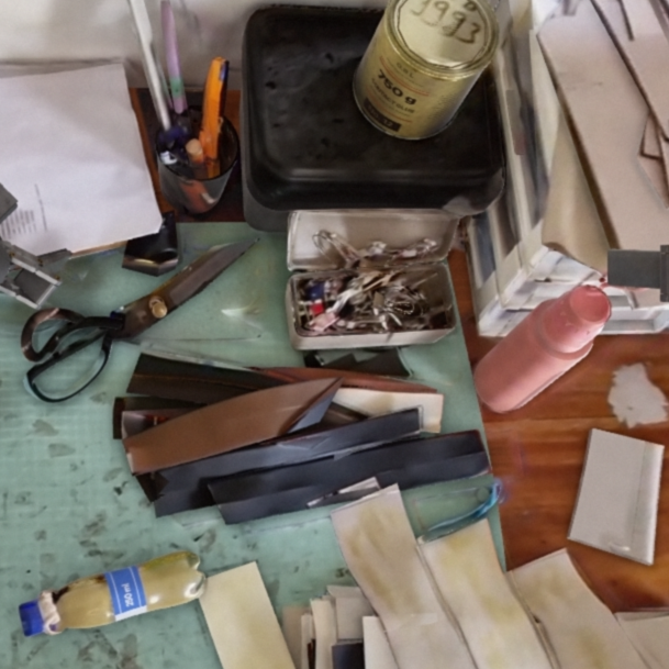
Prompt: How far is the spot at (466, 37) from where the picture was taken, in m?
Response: 1.26 m

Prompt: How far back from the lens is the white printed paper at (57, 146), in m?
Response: 1.39 m

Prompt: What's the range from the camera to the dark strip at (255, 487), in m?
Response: 1.35 m

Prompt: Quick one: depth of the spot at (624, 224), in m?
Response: 1.27 m

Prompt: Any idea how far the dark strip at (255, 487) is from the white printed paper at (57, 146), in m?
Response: 0.41 m

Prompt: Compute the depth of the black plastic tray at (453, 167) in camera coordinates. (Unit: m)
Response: 1.35 m

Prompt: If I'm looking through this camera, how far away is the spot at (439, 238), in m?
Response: 1.42 m

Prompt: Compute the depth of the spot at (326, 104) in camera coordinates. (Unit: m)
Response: 1.34 m

